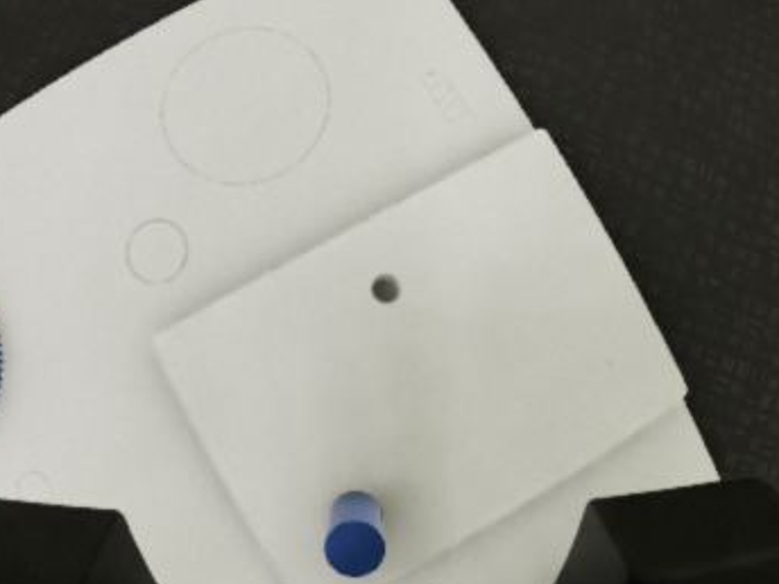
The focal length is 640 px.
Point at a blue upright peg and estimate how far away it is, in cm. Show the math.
Position in the image: (356, 551)
Edge pixels: (326, 534), (382, 534)
Apparent size = 382 - 326 = 56 px
Physical size ≈ 1.4 cm
Distance = focal length * physical size / apparent size = 640 * 1.4 / 56 = 16.0 cm
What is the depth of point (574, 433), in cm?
19.6
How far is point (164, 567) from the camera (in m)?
0.20
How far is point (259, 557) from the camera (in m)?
0.20
